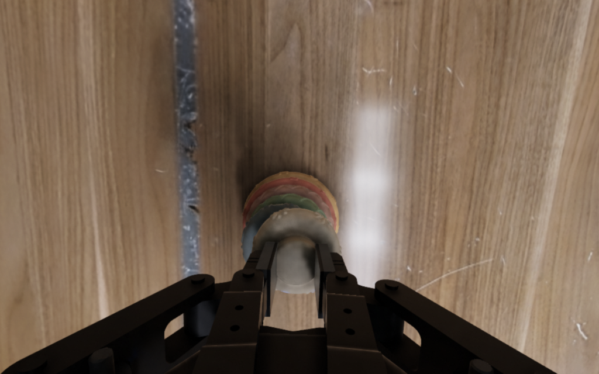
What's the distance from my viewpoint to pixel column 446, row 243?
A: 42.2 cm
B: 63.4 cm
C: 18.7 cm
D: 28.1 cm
D
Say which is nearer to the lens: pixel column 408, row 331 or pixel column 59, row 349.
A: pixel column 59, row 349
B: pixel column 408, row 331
A
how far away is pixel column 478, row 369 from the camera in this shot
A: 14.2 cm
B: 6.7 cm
B
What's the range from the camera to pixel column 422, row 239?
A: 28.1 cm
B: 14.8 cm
A
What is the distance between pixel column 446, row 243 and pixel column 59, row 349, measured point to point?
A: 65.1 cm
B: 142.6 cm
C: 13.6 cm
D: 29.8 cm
D
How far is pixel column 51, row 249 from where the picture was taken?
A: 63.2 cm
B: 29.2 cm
B
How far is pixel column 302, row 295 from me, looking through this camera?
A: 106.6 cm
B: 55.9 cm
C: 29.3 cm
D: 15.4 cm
C
